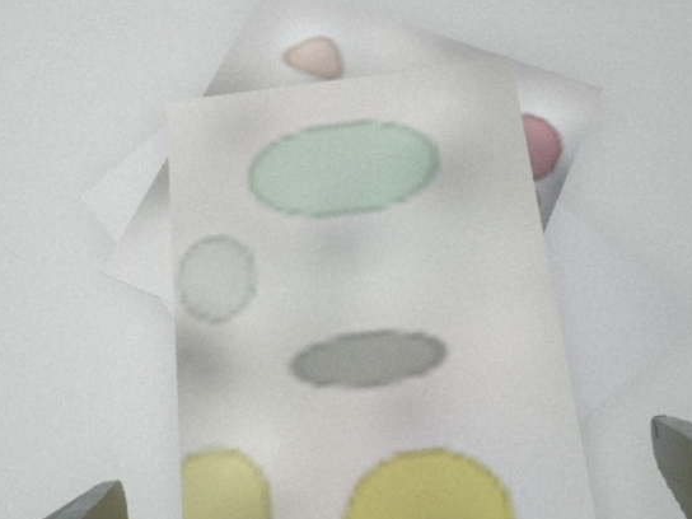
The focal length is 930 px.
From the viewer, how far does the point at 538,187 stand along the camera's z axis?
0.615 feet

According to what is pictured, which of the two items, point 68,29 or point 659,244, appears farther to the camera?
point 68,29

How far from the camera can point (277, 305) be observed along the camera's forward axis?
17.6cm

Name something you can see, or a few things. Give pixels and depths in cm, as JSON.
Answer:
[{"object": "sticker sheet", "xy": [431, 295], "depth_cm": 17.5}]

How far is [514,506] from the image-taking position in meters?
0.160

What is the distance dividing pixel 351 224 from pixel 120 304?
50mm

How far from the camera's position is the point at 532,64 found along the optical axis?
205mm

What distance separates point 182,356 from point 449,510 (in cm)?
5.7

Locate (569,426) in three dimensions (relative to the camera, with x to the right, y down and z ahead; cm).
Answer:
(4.0, 3.0, 16.4)

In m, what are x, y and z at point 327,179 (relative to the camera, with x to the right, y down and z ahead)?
(-0.004, -0.016, 0.185)

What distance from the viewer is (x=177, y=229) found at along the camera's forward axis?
0.602 ft

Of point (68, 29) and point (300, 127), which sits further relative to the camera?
point (68, 29)

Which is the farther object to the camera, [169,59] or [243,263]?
[169,59]

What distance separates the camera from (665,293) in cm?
17.9

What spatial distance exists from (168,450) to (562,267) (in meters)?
0.084

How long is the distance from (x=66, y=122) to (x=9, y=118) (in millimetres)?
13

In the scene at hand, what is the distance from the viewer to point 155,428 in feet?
0.574

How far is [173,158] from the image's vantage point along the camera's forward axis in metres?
0.189
